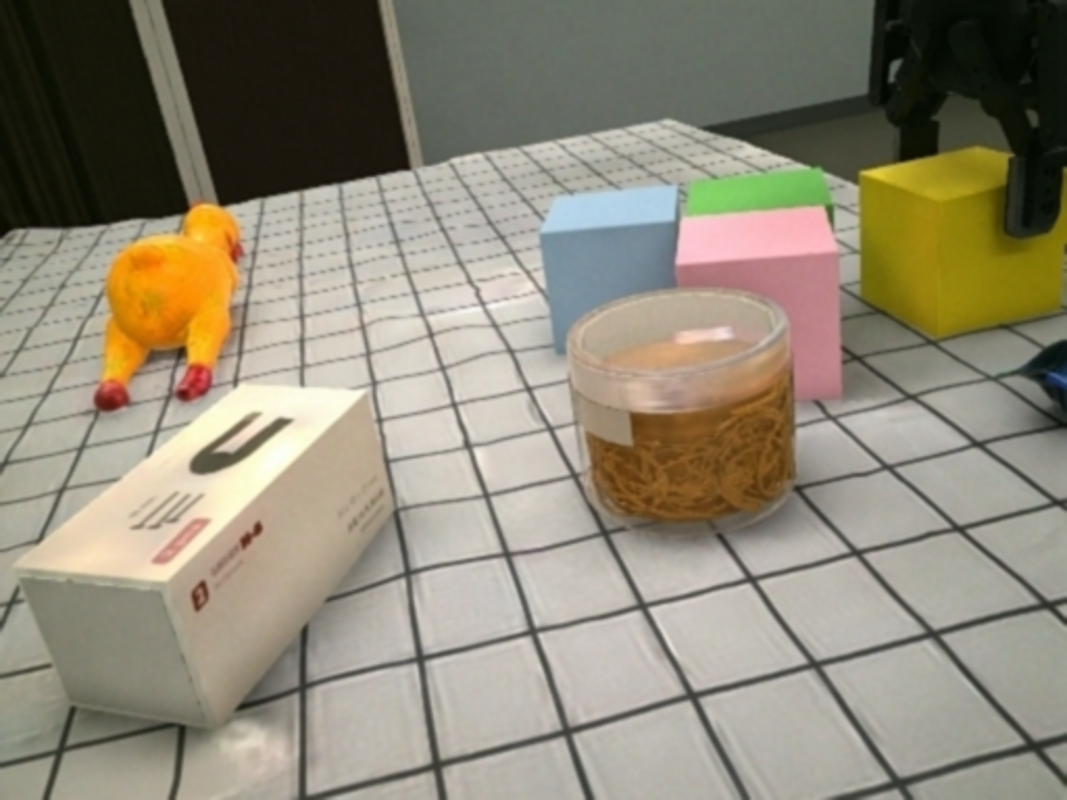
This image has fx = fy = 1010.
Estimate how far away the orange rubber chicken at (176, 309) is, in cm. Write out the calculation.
Real span: about 7.1 cm
Opposite edges: (108, 302), (228, 315)
Span in the image = sqrt((228 - 108)^2 + (315 - 302)^2) = 121 px
Depth = focal length * real span / span in the image = 1010 * 7.1 / 121 = 59.3 cm
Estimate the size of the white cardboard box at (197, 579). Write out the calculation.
Real span: about 13.9 cm
Opposite edges: (62, 687), (378, 437)
Span in the image = sqrt((378 - 62)^2 + (687 - 437)^2) = 403 px
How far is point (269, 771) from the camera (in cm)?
29.4
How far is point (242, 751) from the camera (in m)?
0.30
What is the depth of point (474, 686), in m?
0.31
